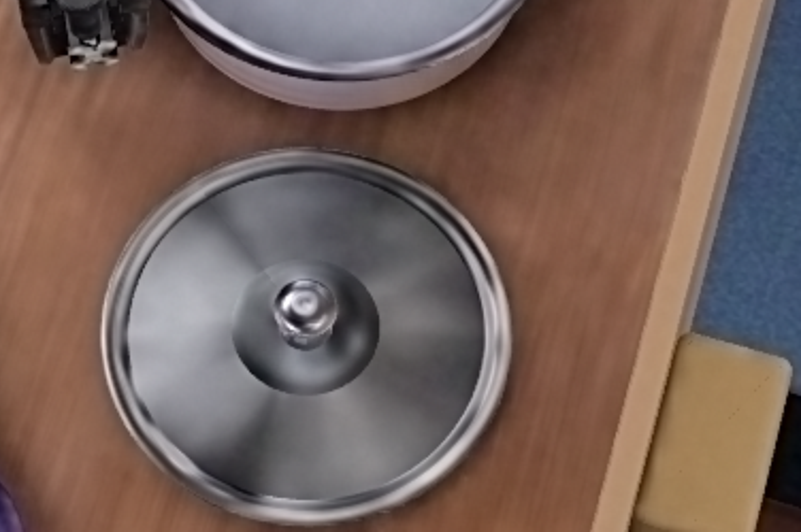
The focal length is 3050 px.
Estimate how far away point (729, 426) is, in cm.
51.6
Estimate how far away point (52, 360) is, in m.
0.681
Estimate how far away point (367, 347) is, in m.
0.674
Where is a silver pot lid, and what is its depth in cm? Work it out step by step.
Position in the image: (275, 273)
Endpoints: (100, 336), (510, 336)
Size in the image = 510 - 100 = 410 px
True size: about 9.1 cm
Depth = focal length * true size / size in the image = 3050 * 9.1 / 410 = 67.7 cm
